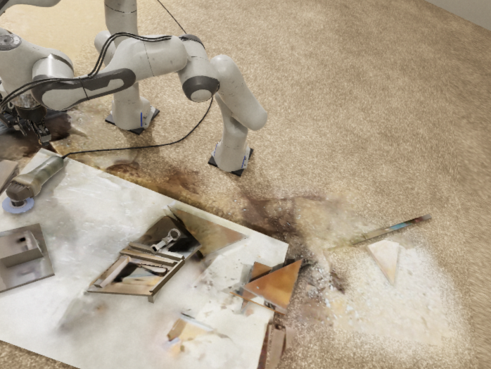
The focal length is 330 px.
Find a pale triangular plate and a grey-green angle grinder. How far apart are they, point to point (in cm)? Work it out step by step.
Pale triangular plate: pixel (379, 254), depth ~ 158.2 cm
Grey-green angle grinder: pixel (13, 203), depth ~ 120.7 cm
Gap in the image plane ~ 145.2 cm
Depth gap = 158.2 - 120.7 = 37.5 cm
Straight-line distance = sqrt(gap in the image plane**2 + depth gap**2) = sqrt(145.2**2 + 37.5**2) = 150.0 cm
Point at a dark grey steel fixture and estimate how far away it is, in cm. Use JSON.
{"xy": [15, 257], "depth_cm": 107.9}
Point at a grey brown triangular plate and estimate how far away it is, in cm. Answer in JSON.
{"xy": [208, 236], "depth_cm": 137.3}
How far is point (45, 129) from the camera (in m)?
1.036
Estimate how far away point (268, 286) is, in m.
1.294
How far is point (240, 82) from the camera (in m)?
1.181
